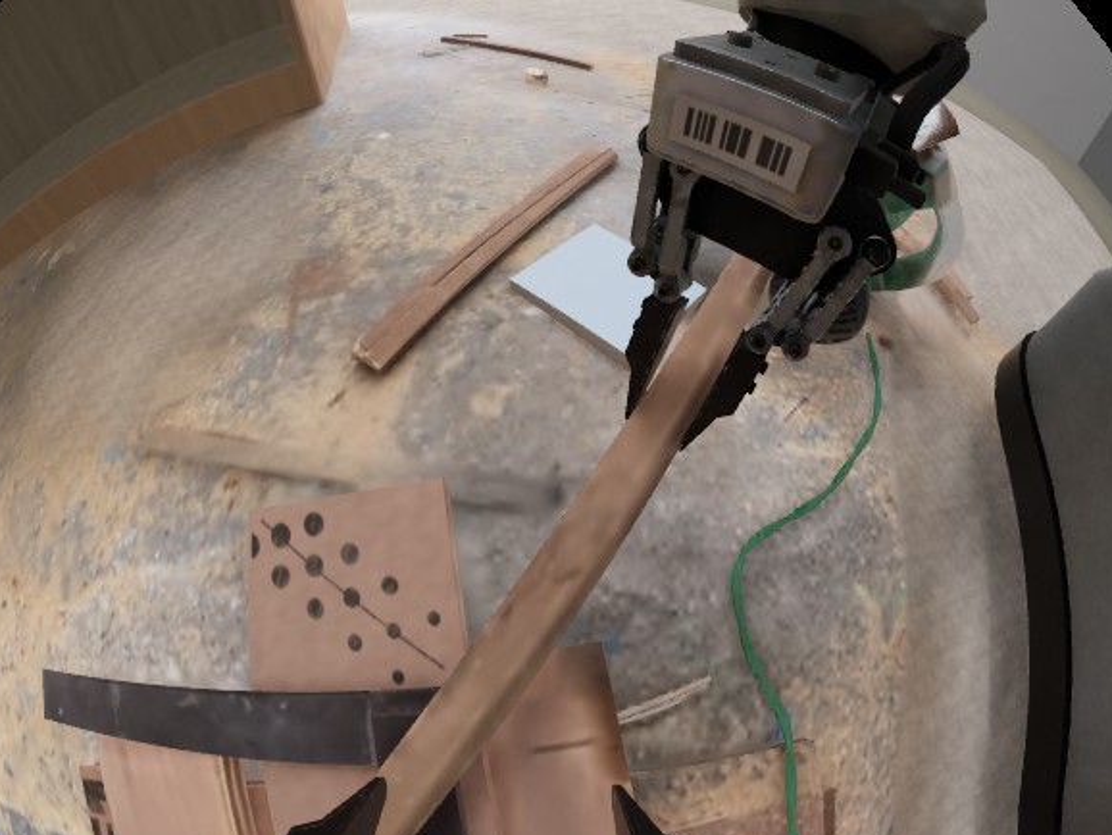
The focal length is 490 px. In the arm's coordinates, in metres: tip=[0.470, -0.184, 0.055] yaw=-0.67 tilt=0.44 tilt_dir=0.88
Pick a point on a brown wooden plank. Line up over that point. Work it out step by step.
Brown wooden plank: pixel (401, 608)
Where the gripper would land: (513, 730)
Offset right in the image ~ -0.054 m
Offset up in the image ~ 0.060 m
Image right, in the arm's axes = (cos(yaw), sin(yaw)) = (cos(-0.67), sin(-0.67)) = (0.784, -0.621)
Image up, in the arm's axes = (-sin(yaw), cos(yaw)) = (0.621, 0.784)
Move = offset right * image right + offset up * image up = -0.054 * (0.784, -0.621) + 0.060 * (0.621, 0.784) = (-0.005, 0.081) m
Target = tip + move = (0.470, -0.184) + (-0.005, 0.081) = (0.465, -0.103) m
Length of the move = sqrt((-0.005)**2 + 0.081**2) = 0.081 m
Lined up already (within 0.02 m)? 0.081 >= 0.02, so no
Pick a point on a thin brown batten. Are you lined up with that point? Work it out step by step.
Thin brown batten: pixel (516, 622)
Where the gripper would land: (513, 730)
Offset right in the image ~ 0.004 m
Offset up in the image ~ 0.052 m
Image right, in the arm's axes = (cos(yaw), sin(yaw)) = (cos(-0.67), sin(-0.67)) = (0.784, -0.621)
Image up, in the arm's axes = (-sin(yaw), cos(yaw)) = (0.621, 0.784)
Move = offset right * image right + offset up * image up = 0.004 * (0.784, -0.621) + 0.052 * (0.621, 0.784) = (0.035, 0.038) m
Target = tip + move = (0.470, -0.184) + (0.035, 0.038) = (0.505, -0.146) m
Length of the move = sqrt(0.035**2 + 0.038**2) = 0.052 m
Lined up (within 0.02 m)? 0.052 >= 0.02, so no
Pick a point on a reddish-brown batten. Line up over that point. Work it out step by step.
Reddish-brown batten: pixel (426, 291)
Where the gripper would land: (513, 730)
Offset right in the image ~ -0.088 m
Offset up in the image ~ 0.343 m
Image right, in the arm's axes = (cos(yaw), sin(yaw)) = (cos(-0.67), sin(-0.67)) = (0.784, -0.621)
Image up, in the arm's axes = (-sin(yaw), cos(yaw)) = (0.621, 0.784)
Move = offset right * image right + offset up * image up = -0.088 * (0.784, -0.621) + 0.343 * (0.621, 0.784) = (0.144, 0.324) m
Target = tip + move = (0.470, -0.184) + (0.144, 0.324) = (0.614, 0.140) m
Length of the move = sqrt(0.144**2 + 0.324**2) = 0.355 m
Lined up already (within 0.02 m)? 0.355 >= 0.02, so no
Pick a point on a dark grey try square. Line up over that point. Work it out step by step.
Dark grey try square: pixel (206, 728)
Where the gripper would land: (513, 730)
Offset right in the image ~ -0.160 m
Offset up in the image ~ -0.017 m
Image right, in the arm's axes = (cos(yaw), sin(yaw)) = (cos(-0.67), sin(-0.67)) = (0.784, -0.621)
Image up, in the arm's axes = (-sin(yaw), cos(yaw)) = (0.621, 0.784)
Move = offset right * image right + offset up * image up = -0.160 * (0.784, -0.621) + (-0.017) * (0.621, 0.784) = (-0.136, 0.086) m
Target = tip + move = (0.470, -0.184) + (-0.136, 0.086) = (0.334, -0.098) m
Length of the move = sqrt((-0.136)**2 + 0.086**2) = 0.161 m
Lined up already (within 0.02 m)? 0.161 >= 0.02, so no
